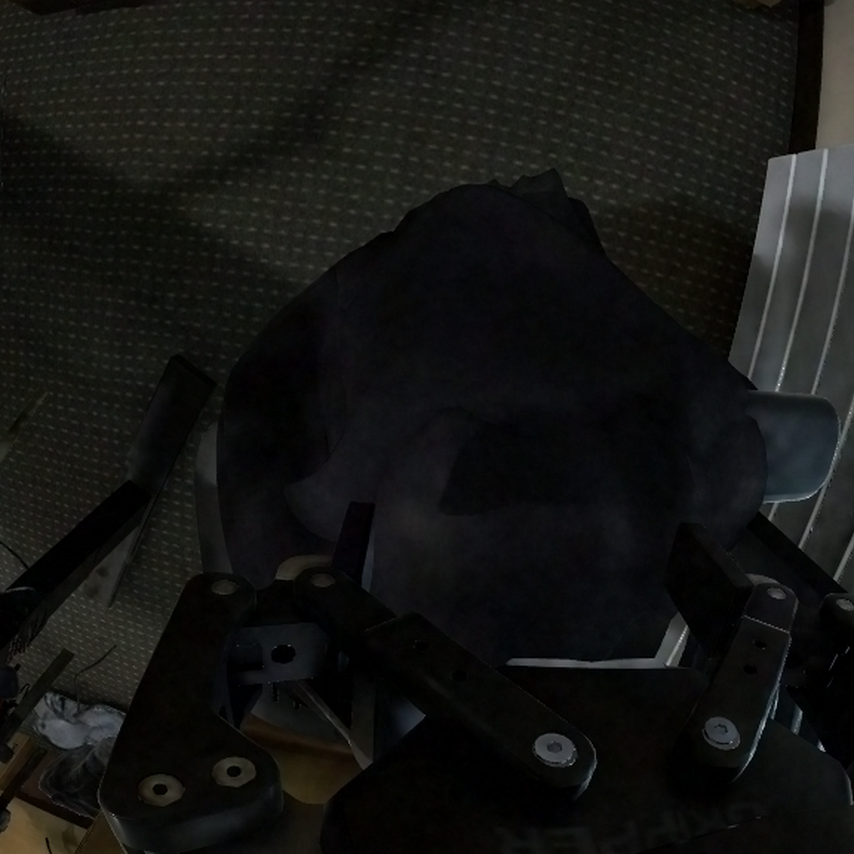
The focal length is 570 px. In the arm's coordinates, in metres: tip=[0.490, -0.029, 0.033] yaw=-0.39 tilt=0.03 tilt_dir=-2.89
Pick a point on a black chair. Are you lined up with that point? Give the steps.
Black chair: pixel (798, 442)
Going straight down, the gripper lands at: (511, 482)
Offset right in the image ≈ 0.141 m
Offset up in the image ≈ 0.015 m
Image right, in the arm's axes = (cos(yaw), sin(yaw)) = (cos(-0.39), sin(-0.39)) = (0.925, -0.380)
Image up, in the arm's axes = (-sin(yaw), cos(yaw)) = (0.380, 0.925)
Move = offset right × image right + offset up × image up = 0.141 × (0.925, -0.380) + 0.015 × (0.380, 0.925) = (0.136, -0.040) m
Goal = tip + move = (0.490, -0.029) + (0.136, -0.040) = (0.626, -0.069) m
Length of the move = √(0.136² + (-0.040)²) = 0.142 m
Lined up (within 0.02 m)? 0.142 ≥ 0.02, so no
